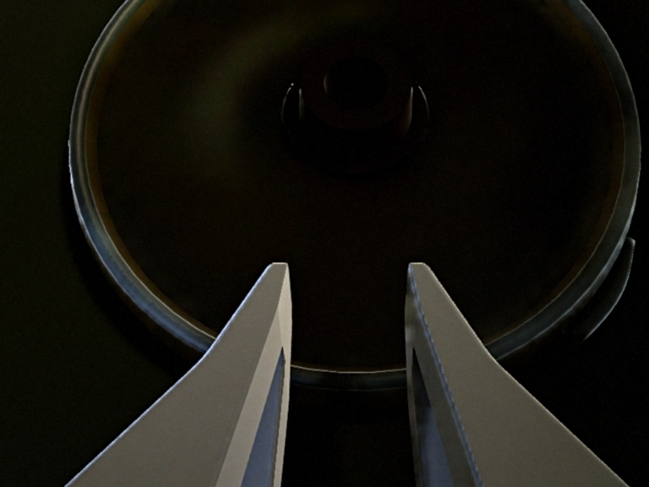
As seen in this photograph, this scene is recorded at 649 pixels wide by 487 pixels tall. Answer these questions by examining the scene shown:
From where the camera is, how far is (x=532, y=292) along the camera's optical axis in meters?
0.16

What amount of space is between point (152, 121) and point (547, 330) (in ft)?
0.37

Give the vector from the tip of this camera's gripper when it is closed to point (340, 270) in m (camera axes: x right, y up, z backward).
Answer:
(-0.001, 0.001, -0.038)

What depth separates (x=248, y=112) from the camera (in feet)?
0.60

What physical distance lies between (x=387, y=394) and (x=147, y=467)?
8.8cm

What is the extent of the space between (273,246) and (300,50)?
60 mm

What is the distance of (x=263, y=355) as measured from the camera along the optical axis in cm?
9.2

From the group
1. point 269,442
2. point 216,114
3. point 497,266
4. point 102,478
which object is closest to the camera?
point 102,478

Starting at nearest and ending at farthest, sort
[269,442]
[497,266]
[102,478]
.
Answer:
[102,478] → [269,442] → [497,266]

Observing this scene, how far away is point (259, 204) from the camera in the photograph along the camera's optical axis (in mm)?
171

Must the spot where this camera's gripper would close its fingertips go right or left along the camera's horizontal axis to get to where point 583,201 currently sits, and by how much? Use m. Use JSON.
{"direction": "right", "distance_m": 0.061}

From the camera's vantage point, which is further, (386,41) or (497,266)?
(386,41)

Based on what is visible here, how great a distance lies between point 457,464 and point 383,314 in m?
0.08

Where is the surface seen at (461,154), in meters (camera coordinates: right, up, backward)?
(0.036, 0.023, -0.175)

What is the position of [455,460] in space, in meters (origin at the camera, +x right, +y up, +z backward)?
(0.015, -0.025, -0.077)

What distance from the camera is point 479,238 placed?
0.17 m

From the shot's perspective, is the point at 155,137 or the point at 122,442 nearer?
the point at 122,442

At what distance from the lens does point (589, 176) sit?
171 mm

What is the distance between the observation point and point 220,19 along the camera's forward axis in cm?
19.5

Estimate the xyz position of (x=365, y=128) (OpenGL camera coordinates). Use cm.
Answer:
(1.0, 2.8, -16.2)

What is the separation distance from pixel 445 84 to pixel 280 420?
11.0 cm

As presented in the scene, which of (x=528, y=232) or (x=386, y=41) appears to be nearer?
(x=528, y=232)

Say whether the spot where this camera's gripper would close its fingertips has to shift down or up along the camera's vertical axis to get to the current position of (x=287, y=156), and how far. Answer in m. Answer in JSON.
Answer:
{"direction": "up", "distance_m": 0.031}

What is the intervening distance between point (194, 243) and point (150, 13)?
0.247 ft

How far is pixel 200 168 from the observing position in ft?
0.57

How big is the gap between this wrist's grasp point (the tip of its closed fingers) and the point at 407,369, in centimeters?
1.8

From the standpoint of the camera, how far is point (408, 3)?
0.644ft
